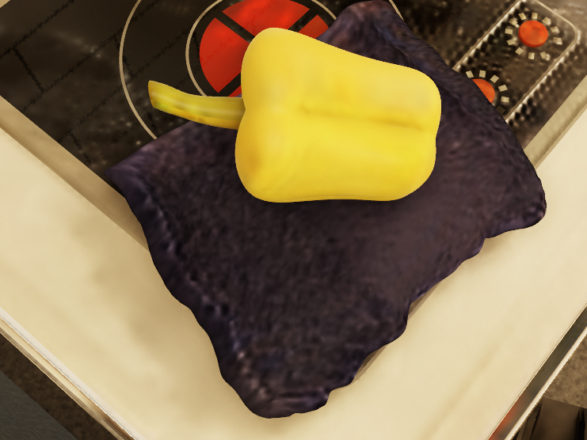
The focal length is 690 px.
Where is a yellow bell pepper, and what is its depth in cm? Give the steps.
Position in the image: (339, 115)
Endpoints: (267, 200), (317, 40)
Size in the image = √((317 − 267)² + (200 − 40)²) = 168 px
Physical size ≈ 4.4 cm
Depth = focal length × physical size ÷ size in the image = 690 × 4.4 ÷ 168 = 18.1 cm
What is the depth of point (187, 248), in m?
0.221
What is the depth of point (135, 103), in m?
0.247
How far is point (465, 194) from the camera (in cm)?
22.4
